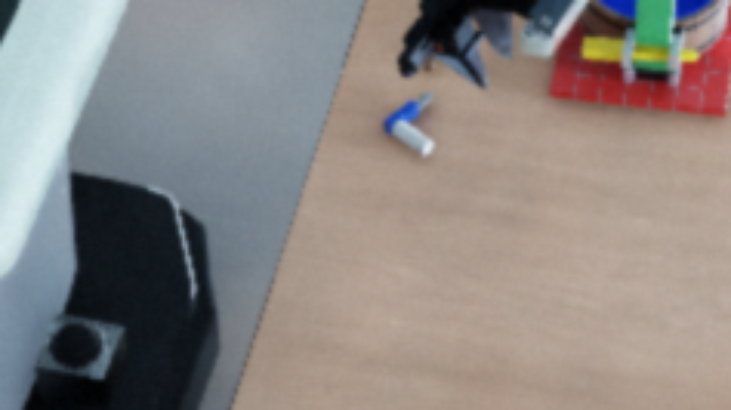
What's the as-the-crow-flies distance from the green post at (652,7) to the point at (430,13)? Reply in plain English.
Around 0.20 meters, point to point.
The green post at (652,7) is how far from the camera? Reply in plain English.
Approximately 2.42 meters.
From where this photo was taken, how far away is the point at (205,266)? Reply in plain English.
I'd say 3.22 meters.
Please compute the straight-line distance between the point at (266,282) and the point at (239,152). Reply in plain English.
Close to 0.19 meters.
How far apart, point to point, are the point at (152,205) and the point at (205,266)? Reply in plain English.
Just about 0.09 meters.
